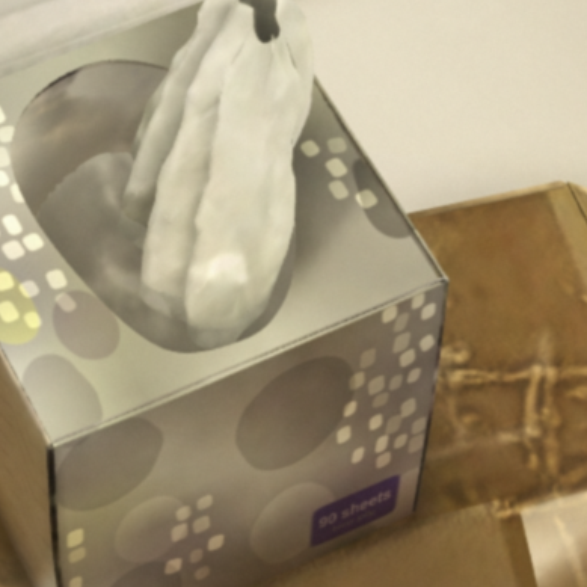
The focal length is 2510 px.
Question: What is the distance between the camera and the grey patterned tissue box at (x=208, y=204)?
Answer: 24.9 inches or so.

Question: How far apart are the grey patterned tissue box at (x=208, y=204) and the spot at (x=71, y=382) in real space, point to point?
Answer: Around 2.2 inches.

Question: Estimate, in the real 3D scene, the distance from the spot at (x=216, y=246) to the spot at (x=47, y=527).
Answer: Somewhere around 3.6 inches.

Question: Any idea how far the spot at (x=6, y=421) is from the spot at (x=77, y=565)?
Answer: About 2.0 inches apart.

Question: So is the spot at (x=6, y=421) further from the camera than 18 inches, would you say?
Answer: yes

